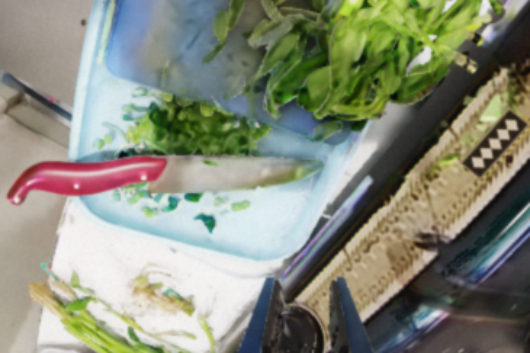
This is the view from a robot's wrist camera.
Input: Say whether the kitchen knife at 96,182 is left of the gripper. (yes/no)
Output: yes
Input: What's the sideways correction so the jaws line up with the light blue cutting board tray at 266,217? Roughly is fine. Reply in plain English.
Output: Maybe 0.03m left.
Input: In a straight line, how far is the point at 288,79 from the fingertips? Roughly is fine. Reply in plain English.
Output: The point at 288,79 is 0.13m away.
Input: What is the up/down distance the TCP must travel in the tool frame to align with the kitchen knife? Roughly is fine. Reply in plain English.
Output: The kitchen knife is 0.04m up.
Input: how far are the fingertips from the point at 96,48? Roughly is fine. Reply in plain English.
Output: Estimated at 0.19m.
Input: How far to the side of the end effector does the point at 58,183 lie? Roughly is fine. Reply in plain English.
Output: Should be 0.17m left.
